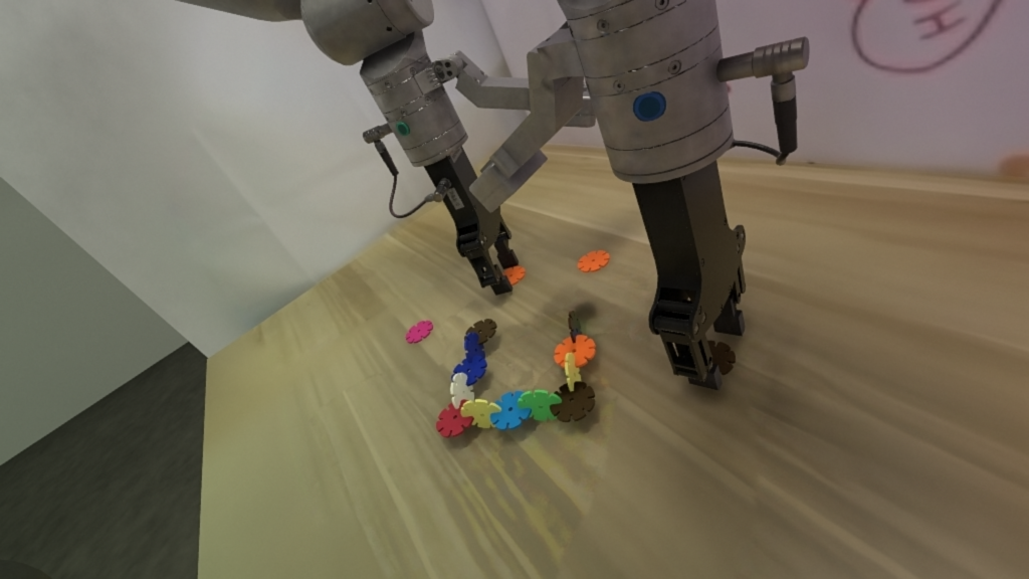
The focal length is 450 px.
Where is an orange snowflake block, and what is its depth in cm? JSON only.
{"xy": [585, 343], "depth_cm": 34.6}
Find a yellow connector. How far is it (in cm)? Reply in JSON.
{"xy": [480, 407], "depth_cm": 32.8}
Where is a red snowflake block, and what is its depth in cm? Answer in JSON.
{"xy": [445, 417], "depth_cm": 34.6}
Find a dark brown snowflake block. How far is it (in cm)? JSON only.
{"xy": [578, 414], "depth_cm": 29.8}
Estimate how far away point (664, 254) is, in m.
0.24
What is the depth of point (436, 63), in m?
0.35
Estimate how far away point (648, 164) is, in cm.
20.1
